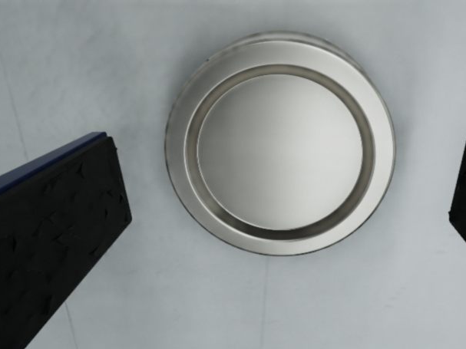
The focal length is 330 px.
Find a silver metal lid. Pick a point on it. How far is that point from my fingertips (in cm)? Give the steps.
Where the fingertips would meet: at (287, 179), depth ≈ 8.9 cm
Silver metal lid: at (286, 173), depth ≈ 10.7 cm
Forward = object depth - fingertip depth = 10.7 - 8.9 = 1.8 cm
Right of the fingertips ≈ 0.0 cm
Down from the fingertips ≈ -0.2 cm
Total distance = sqrt(forward^2 + right^2 + down^2) = sqrt(1.8^2 + 0.0^2 + (-0.2)^2) = 1.8 cm
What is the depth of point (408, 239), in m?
0.136
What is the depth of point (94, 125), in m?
0.119
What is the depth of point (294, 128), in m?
0.100
